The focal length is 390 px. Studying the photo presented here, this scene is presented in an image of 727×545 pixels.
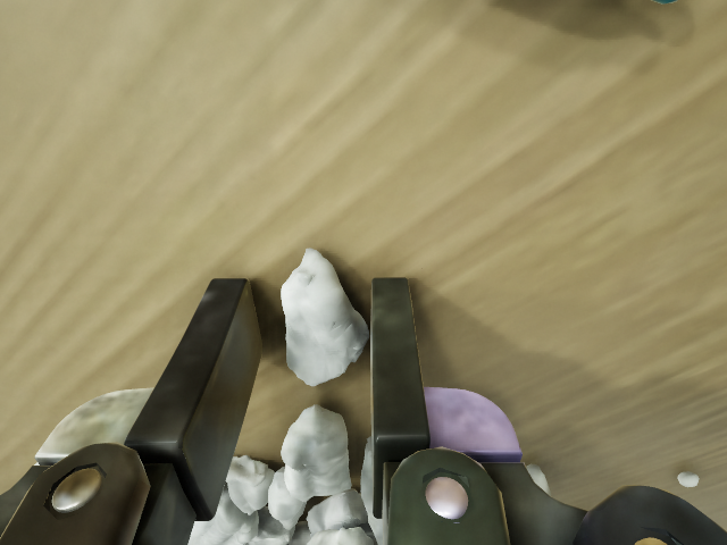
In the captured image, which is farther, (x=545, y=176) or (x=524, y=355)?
(x=524, y=355)

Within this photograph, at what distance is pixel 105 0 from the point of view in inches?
2.17

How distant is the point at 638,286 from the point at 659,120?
3.4cm

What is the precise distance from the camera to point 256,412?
106mm

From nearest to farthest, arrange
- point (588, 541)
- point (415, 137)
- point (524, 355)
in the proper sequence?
point (588, 541) < point (415, 137) < point (524, 355)

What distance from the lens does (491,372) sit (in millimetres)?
96

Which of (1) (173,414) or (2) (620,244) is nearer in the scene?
(1) (173,414)

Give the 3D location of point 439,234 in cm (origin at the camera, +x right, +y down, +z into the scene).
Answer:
(1.4, -0.7, 7.5)

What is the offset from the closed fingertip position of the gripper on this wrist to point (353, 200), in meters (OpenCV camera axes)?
(0.009, -0.023, -0.014)

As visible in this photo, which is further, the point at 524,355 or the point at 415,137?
the point at 524,355

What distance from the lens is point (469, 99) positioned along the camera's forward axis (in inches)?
2.42

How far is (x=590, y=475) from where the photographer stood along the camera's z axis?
0.398 feet

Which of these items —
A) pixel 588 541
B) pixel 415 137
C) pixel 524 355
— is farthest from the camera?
pixel 524 355

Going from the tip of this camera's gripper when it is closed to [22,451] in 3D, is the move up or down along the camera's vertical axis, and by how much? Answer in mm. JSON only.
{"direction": "down", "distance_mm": 44}

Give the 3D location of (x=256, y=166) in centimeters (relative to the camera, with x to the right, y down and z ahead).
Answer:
(-1.9, -1.8, 6.8)

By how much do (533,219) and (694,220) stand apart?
0.030 meters

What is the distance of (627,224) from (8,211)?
0.115 m

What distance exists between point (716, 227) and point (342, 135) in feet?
0.233

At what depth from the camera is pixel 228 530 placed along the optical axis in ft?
0.393

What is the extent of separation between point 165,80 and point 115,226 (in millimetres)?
30

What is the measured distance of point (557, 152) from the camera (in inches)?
2.60

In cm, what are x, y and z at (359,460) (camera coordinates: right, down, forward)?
(-0.1, 5.6, 11.8)

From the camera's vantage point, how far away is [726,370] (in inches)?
3.73

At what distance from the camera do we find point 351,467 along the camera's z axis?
4.75 inches

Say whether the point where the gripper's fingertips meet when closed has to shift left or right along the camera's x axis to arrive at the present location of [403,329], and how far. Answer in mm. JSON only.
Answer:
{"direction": "right", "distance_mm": 17}

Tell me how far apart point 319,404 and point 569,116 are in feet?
0.279

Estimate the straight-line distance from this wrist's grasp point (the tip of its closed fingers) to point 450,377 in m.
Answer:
0.038
